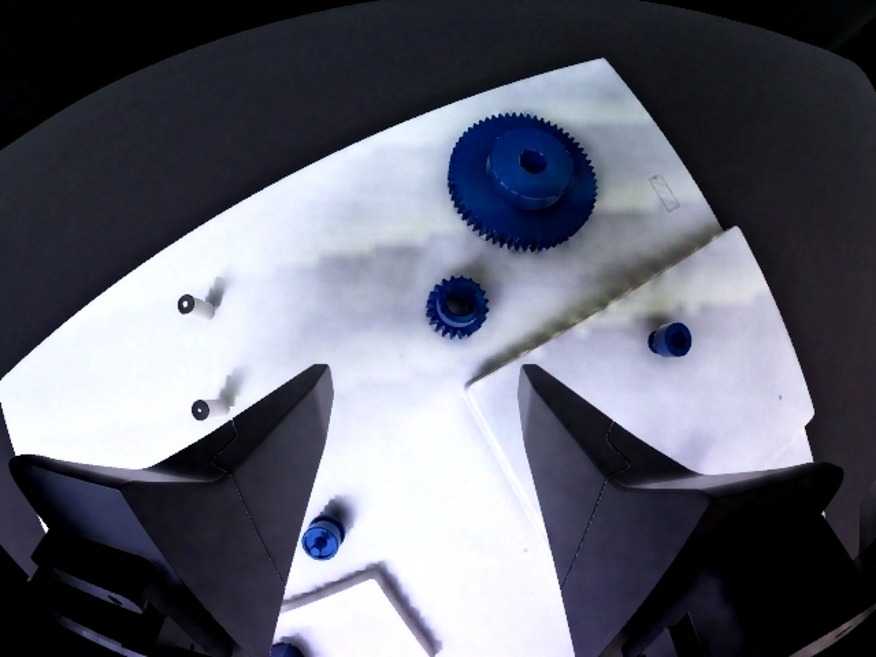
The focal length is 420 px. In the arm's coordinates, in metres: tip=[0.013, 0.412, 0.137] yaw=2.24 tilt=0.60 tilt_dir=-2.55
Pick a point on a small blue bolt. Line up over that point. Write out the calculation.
Small blue bolt: pixel (667, 336)
Spot straight below the gripper: (422, 382)
Error right in the image ~ 0.086 m
Error up in the image ~ 0.015 m
Image right, in the arm's axes = (cos(yaw), sin(yaw)) = (cos(2.24), sin(2.24)) = (-0.620, 0.784)
Image up, in the arm's axes = (-sin(yaw), cos(yaw)) = (-0.784, -0.620)
Move = error right * image right + error up * image up = 0.086 * (-0.620, 0.784) + 0.015 * (-0.784, -0.620) = (-0.065, 0.058) m
Goal = tip + move = (0.013, 0.412) + (-0.065, 0.058) = (-0.052, 0.470) m
Distance to move = sqrt((-0.065)**2 + 0.058**2) = 0.087 m
Already lined up (within 0.02 m)? 0.087 >= 0.02, so no
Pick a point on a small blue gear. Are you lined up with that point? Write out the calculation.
Small blue gear: pixel (471, 296)
Spot straight below the gripper: (422, 382)
Error right in the image ~ 0.017 m
Error up in the image ~ 0.030 m
Image right, in the arm's axes = (cos(yaw), sin(yaw)) = (cos(2.24), sin(2.24)) = (-0.620, 0.784)
Image up, in the arm's axes = (-sin(yaw), cos(yaw)) = (-0.784, -0.620)
Move = error right * image right + error up * image up = 0.017 * (-0.620, 0.784) + 0.030 * (-0.784, -0.620) = (-0.034, -0.005) m
Goal = tip + move = (0.013, 0.412) + (-0.034, -0.005) = (-0.021, 0.407) m
Distance to move = sqrt((-0.034)**2 + (-0.005)**2) = 0.034 m
Lined up (within 0.02 m)? 0.034 >= 0.02, so no
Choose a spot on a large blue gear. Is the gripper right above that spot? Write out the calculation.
Large blue gear: pixel (501, 185)
Spot straight below the gripper: (422, 382)
Error right in the image ~ 0.029 m
Error up in the image ~ 0.072 m
Image right, in the arm's axes = (cos(yaw), sin(yaw)) = (cos(2.24), sin(2.24)) = (-0.620, 0.784)
Image up, in the arm's axes = (-sin(yaw), cos(yaw)) = (-0.784, -0.620)
Move = error right * image right + error up * image up = 0.029 * (-0.620, 0.784) + 0.072 * (-0.784, -0.620) = (-0.074, -0.022) m
Goal = tip + move = (0.013, 0.412) + (-0.074, -0.022) = (-0.061, 0.390) m
Distance to move = sqrt((-0.074)**2 + (-0.022)**2) = 0.077 m
Lined up (within 0.02 m)? 0.077 >= 0.02, so no
